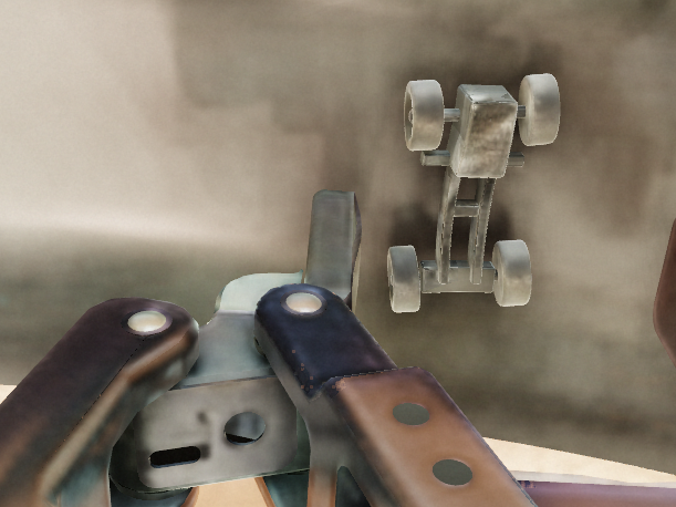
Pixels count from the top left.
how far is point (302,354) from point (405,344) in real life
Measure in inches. 3.1
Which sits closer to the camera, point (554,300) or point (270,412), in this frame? point (270,412)
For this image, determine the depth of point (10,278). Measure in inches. 6.9
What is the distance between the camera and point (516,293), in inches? 6.8
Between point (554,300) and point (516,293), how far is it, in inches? 0.7
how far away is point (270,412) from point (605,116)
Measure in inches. 3.5
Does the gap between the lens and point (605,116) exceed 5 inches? yes
